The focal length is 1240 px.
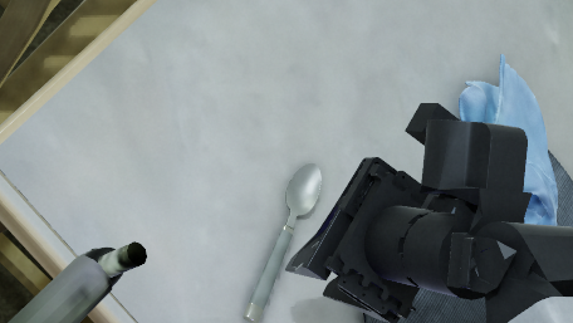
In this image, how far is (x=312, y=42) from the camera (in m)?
1.19

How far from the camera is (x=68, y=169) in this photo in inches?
39.49

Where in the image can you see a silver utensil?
[304, 190]

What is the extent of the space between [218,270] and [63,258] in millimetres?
145

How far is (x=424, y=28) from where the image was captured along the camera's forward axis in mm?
1282

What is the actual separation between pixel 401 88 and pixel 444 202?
405 mm

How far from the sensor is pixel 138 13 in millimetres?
1080

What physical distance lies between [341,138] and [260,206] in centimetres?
12.3

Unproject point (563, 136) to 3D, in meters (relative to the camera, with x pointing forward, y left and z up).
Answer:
(1.370, -0.307, 0.028)

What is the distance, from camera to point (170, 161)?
3.484 ft

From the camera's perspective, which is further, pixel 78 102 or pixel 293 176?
pixel 293 176

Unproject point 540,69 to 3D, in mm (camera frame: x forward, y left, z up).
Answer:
(1374, -283, 102)

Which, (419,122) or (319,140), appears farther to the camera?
(319,140)

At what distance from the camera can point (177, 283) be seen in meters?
1.04

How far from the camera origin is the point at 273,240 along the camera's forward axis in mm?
1105

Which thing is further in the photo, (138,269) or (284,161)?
(284,161)

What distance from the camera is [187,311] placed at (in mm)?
1036

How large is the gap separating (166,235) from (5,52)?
0.29 m
